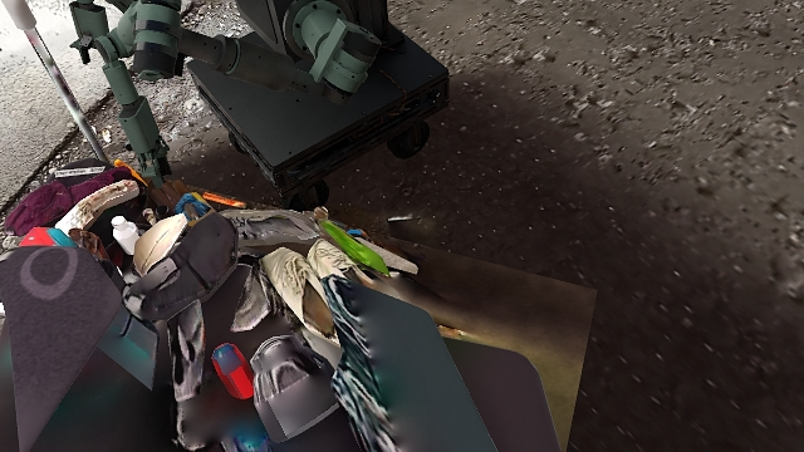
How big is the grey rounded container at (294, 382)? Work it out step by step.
Physical size ≈ 16.0 cm
Opposite edges: (271, 337), (312, 426)
Apparent size = √((312 - 271)² + (426 - 337)²) = 98 px
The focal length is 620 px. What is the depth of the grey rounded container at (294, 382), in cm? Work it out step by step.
Distance = focal length · physical size / apparent size = 620 · 16.0 / 98 = 101.2 cm
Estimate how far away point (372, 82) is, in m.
1.75
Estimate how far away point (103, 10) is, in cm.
175.3
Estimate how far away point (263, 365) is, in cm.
101.0
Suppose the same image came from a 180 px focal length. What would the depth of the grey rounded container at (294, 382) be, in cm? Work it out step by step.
Distance = focal length · physical size / apparent size = 180 · 16.0 / 98 = 29.4 cm
